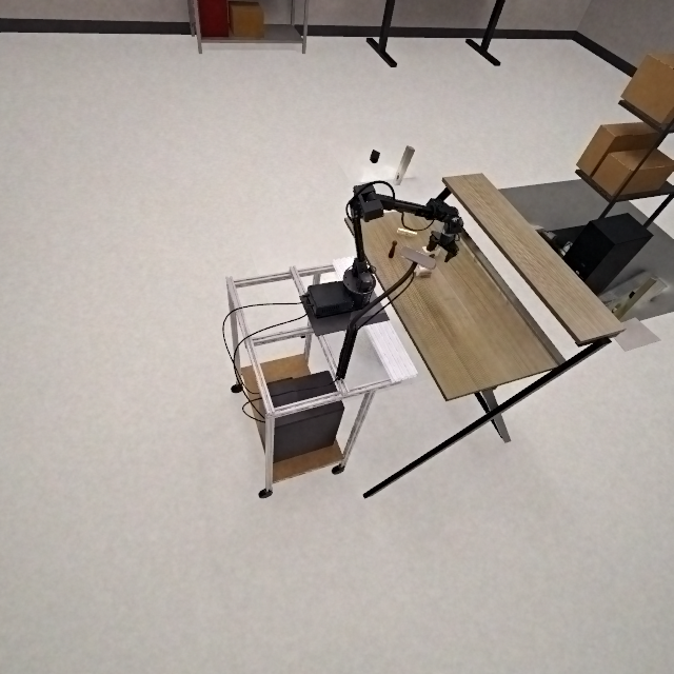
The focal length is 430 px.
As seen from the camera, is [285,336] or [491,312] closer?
[285,336]

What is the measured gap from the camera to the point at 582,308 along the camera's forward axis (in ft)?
4.216

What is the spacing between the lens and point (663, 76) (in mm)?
2003

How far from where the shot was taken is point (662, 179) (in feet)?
7.883

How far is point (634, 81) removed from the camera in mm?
2126

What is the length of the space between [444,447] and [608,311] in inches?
26.63

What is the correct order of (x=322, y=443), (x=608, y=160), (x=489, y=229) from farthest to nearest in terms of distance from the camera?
1. (x=608, y=160)
2. (x=322, y=443)
3. (x=489, y=229)

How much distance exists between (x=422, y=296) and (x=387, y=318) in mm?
167

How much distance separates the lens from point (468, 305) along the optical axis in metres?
1.415

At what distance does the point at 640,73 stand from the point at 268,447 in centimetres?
247.6

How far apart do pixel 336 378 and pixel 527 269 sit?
28.34 inches

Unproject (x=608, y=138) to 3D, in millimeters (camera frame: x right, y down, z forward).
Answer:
(1460, -1069, 2306)

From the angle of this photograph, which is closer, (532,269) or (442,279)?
(532,269)

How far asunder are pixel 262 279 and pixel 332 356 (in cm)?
37.6

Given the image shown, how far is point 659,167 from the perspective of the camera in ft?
7.558

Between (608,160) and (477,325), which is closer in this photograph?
(477,325)

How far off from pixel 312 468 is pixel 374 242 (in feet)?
2.801

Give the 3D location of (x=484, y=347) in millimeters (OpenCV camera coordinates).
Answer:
(455, 31, 1317)

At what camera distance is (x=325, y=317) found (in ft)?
4.284

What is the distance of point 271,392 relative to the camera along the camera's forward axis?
1404 millimetres

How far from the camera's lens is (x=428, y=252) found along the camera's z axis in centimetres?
150.8

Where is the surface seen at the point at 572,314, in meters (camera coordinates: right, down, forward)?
(0.694, -0.067, 1.262)

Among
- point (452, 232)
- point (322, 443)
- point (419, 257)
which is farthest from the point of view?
point (322, 443)
